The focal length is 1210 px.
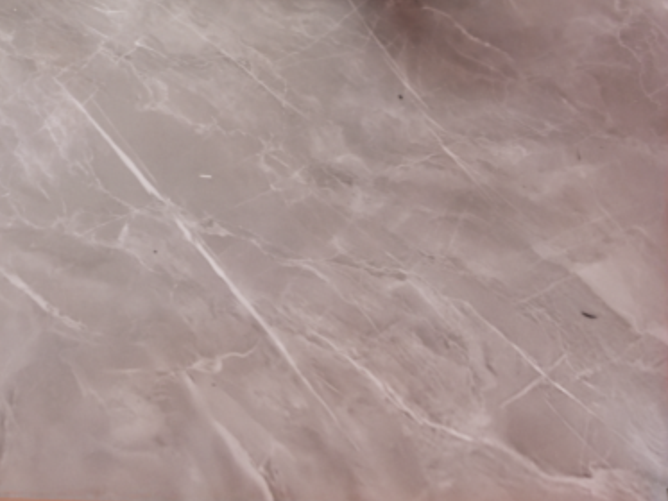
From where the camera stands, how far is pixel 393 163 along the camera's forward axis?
967 mm

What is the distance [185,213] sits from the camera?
97.3cm

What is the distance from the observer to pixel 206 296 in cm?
96.6

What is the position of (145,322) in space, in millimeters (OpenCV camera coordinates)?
(-142, 55, 967)

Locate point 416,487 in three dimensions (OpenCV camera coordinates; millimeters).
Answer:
(65, 182, 943)

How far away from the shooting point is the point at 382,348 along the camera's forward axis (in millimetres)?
954

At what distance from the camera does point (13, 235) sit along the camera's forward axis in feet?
3.21

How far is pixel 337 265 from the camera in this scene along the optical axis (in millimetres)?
962

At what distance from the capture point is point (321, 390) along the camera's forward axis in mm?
954

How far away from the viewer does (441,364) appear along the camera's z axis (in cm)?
95.0

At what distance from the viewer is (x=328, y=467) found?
37.35 inches

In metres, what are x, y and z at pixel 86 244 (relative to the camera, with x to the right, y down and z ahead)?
(-0.189, -0.006, 0.976)
